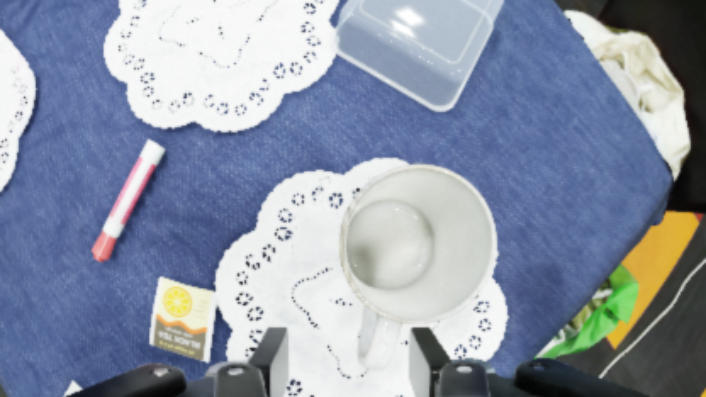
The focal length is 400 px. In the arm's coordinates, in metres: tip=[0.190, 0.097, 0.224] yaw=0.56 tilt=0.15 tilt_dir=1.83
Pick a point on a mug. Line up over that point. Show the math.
Mug: pixel (404, 224)
Going straight down, the gripper lands at: (336, 293)
Error right in the image: about 0.057 m
Error up in the image: about 0.057 m
Image right, in the arm's axes = (cos(yaw), sin(yaw)) = (cos(0.56), sin(0.56)) = (0.847, 0.531)
Image up, in the arm's axes = (-sin(yaw), cos(yaw)) = (-0.531, 0.847)
Move = error right * image right + error up * image up = 0.057 * (0.847, 0.531) + 0.057 * (-0.531, 0.847) = (0.018, 0.079) m
Goal = tip + move = (0.190, 0.097) + (0.018, 0.079) = (0.208, 0.176) m
Distance to move = sqrt(0.018^2 + 0.079^2) = 0.081 m
Lined up before the move (within 0.02 m)? 0.081 >= 0.02, so no
